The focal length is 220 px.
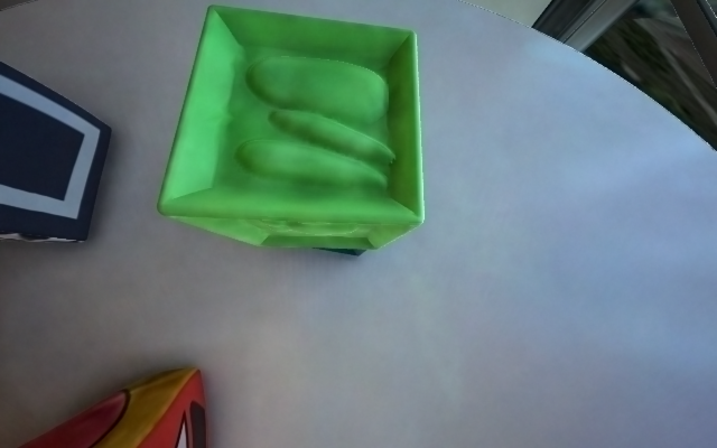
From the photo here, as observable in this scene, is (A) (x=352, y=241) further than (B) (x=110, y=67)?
No

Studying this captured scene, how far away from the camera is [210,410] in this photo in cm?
12.7

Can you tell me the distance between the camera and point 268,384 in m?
0.13

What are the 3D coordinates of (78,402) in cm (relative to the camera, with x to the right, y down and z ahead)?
(-15.7, 10.0, 12.3)

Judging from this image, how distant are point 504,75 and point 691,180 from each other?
0.616ft

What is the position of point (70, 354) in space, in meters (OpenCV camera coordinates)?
(-0.168, 0.076, 0.127)

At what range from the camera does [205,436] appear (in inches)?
4.69

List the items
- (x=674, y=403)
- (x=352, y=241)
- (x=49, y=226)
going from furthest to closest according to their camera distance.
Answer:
(x=674, y=403) → (x=49, y=226) → (x=352, y=241)

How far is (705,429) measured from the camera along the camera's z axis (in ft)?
0.49

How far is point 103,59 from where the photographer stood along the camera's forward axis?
0.553 feet

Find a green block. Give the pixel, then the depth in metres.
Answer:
(327, 102), 0.052 metres

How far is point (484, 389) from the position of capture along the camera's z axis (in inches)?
5.59

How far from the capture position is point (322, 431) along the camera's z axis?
12.9 cm

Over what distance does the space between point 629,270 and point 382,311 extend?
0.20m

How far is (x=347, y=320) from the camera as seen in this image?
144 millimetres

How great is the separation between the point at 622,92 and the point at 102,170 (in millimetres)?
437

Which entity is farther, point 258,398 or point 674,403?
point 674,403

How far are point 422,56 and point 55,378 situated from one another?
13.33 inches
